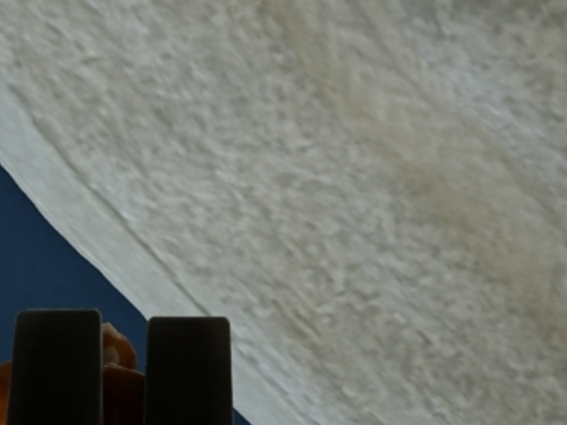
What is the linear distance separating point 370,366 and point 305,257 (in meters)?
0.02

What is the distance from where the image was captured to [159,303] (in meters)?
0.23

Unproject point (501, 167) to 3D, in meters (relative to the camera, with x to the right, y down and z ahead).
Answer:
(0.031, -0.006, 0.200)

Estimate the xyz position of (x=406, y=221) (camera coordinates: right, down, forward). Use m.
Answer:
(0.018, 0.001, 0.208)

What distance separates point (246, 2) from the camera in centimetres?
19.1

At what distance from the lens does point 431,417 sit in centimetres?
22.8

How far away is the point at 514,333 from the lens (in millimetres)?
216

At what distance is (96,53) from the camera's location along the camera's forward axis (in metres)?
0.20

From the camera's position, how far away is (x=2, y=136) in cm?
22.0

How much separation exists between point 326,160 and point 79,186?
0.04 meters

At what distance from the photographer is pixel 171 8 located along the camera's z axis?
0.637ft

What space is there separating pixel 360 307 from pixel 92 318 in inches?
4.28

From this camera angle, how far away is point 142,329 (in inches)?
9.56

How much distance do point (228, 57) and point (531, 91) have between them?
0.04 m

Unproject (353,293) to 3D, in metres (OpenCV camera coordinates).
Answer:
(0.011, 0.012, 0.220)

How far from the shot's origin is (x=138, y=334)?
0.24m
